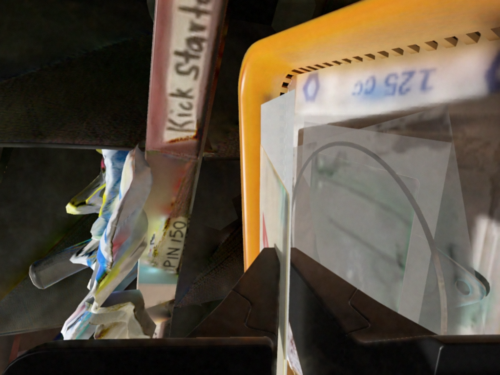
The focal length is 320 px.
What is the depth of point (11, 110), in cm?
22.9
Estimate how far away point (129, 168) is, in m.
0.217
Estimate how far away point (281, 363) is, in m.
0.092
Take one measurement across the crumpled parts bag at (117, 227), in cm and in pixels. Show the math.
Actual size ≈ 4.7 cm
Edges: (92, 225), (147, 230)
Size in the image = √((147 − 92)² + (230 − 225)²) = 55 px
